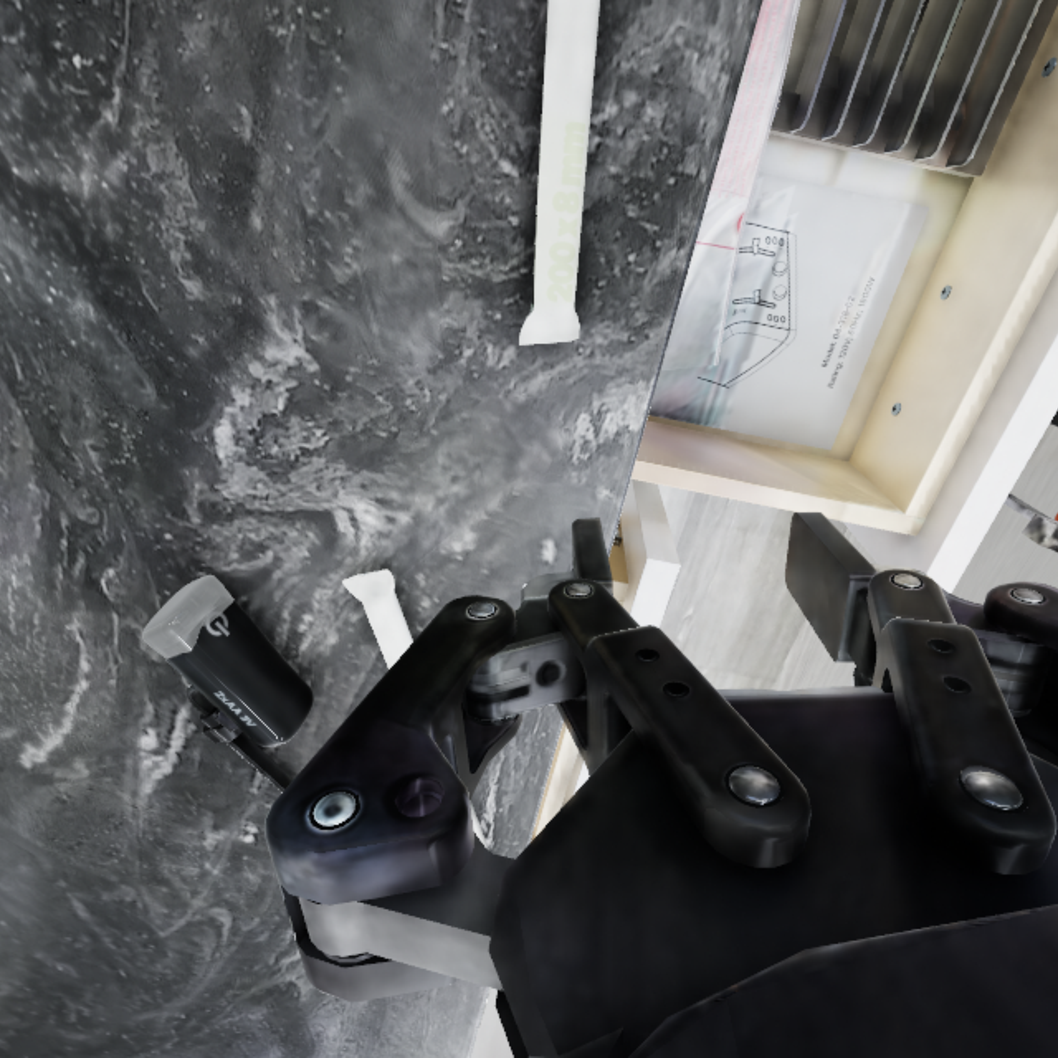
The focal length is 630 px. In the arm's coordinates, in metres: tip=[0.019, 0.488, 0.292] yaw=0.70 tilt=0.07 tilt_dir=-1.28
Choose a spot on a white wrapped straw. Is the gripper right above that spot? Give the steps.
White wrapped straw: at (566, 209)
Spot straight below the gripper: (628, 355)
Gap right in the image ≈ -0.033 m
Gap up in the image ≈ 0.082 m
Image right, in the arm's axes = (cos(yaw), sin(yaw)) = (cos(0.70), sin(0.70)) = (0.765, 0.644)
Image up, in the arm's axes = (-sin(yaw), cos(yaw)) = (-0.644, 0.765)
Move = gap right * image right + gap up * image up = -0.033 * (0.765, 0.644) + 0.082 * (-0.644, 0.765) = (-0.078, 0.041) m
Goal = tip + move = (0.019, 0.488) + (-0.078, 0.041) = (-0.059, 0.529) m
Distance to move = sqrt((-0.078)^2 + 0.041^2) = 0.088 m
Lined up (within 0.02 m)? 0.088 >= 0.02, so no
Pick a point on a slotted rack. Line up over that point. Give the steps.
Slotted rack: at (865, 111)
Spot straight below the gripper: (628, 355)
Gap right in the image ≈ 0.113 m
Gap up in the image ≈ 0.119 m
Image right, in the arm's axes = (cos(yaw), sin(yaw)) = (cos(0.70), sin(0.70)) = (0.765, 0.644)
Image up, in the arm's axes = (-sin(yaw), cos(yaw)) = (-0.644, 0.765)
Move = gap right * image right + gap up * image up = 0.113 * (0.765, 0.644) + 0.119 * (-0.644, 0.765) = (0.010, 0.164) m
Goal = tip + move = (0.019, 0.488) + (0.010, 0.164) = (0.029, 0.652) m
Distance to move = sqrt(0.010^2 + 0.164^2) = 0.164 m
Lined up to begin with (within 0.02 m)? 0.164 >= 0.02, so no
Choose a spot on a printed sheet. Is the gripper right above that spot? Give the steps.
Printed sheet: at (804, 372)
Spot straight below the gripper: (628, 355)
Gap right in the image ≈ 0.107 m
Gap up in the image ≈ -0.014 m
Image right, in the arm's axes = (cos(yaw), sin(yaw)) = (cos(0.70), sin(0.70)) = (0.765, 0.644)
Image up, in the arm's axes = (-sin(yaw), cos(yaw)) = (-0.644, 0.765)
Move = gap right * image right + gap up * image up = 0.107 * (0.765, 0.644) + (-0.014) * (-0.644, 0.765) = (0.091, 0.058) m
Goal = tip + move = (0.019, 0.488) + (0.091, 0.058) = (0.110, 0.546) m
Distance to move = sqrt(0.091^2 + 0.058^2) = 0.108 m
Lined up (within 0.02 m)? 0.108 >= 0.02, so no
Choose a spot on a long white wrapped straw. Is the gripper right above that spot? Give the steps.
Long white wrapped straw: at (384, 599)
Spot straight below the gripper: (628, 355)
Gap right in the image ≈ -0.119 m
Gap up in the image ≈ -0.071 m
Image right, in the arm's axes = (cos(yaw), sin(yaw)) = (cos(0.70), sin(0.70)) = (0.765, 0.644)
Image up, in the arm's axes = (-sin(yaw), cos(yaw)) = (-0.644, 0.765)
Move = gap right * image right + gap up * image up = -0.119 * (0.765, 0.644) + (-0.071) * (-0.644, 0.765) = (-0.045, -0.131) m
Goal = tip + move = (0.019, 0.488) + (-0.045, -0.131) = (-0.026, 0.357) m
Distance to move = sqrt((-0.045)^2 + (-0.131)^2) = 0.139 m
Lined up (within 0.02 m)? 0.139 >= 0.02, so no
